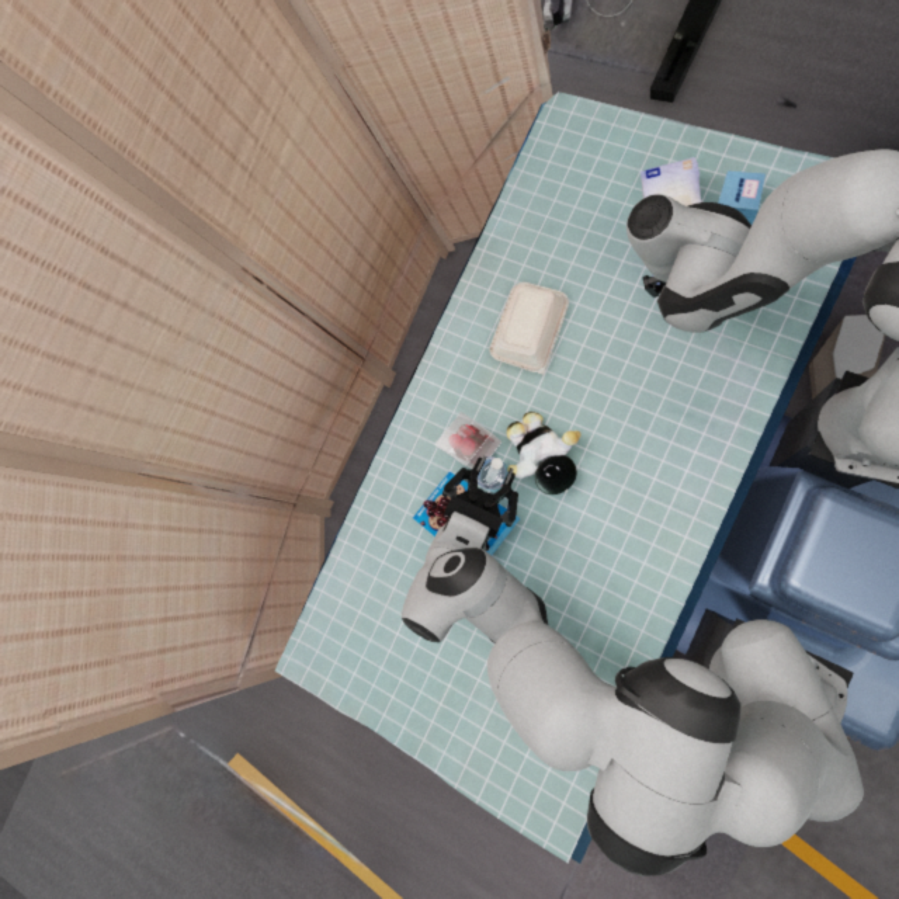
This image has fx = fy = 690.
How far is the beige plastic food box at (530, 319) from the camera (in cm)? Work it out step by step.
True size: about 16.2 cm
Edges: (516, 363), (542, 287)
Apparent size = sqrt((542 - 516)^2 + (363 - 287)^2) = 80 px
Distance from the camera = focal length * true size / apparent size = 690 * 16.2 / 80 = 139.7 cm
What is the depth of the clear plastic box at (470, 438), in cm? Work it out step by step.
True size: about 8.4 cm
Edges: (455, 460), (480, 425)
Apparent size = sqrt((480 - 455)^2 + (460 - 425)^2) = 43 px
Distance from the camera = focal length * true size / apparent size = 690 * 8.4 / 43 = 134.8 cm
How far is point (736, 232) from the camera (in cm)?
98.5
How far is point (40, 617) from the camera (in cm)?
118.7
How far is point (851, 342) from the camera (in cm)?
193.7
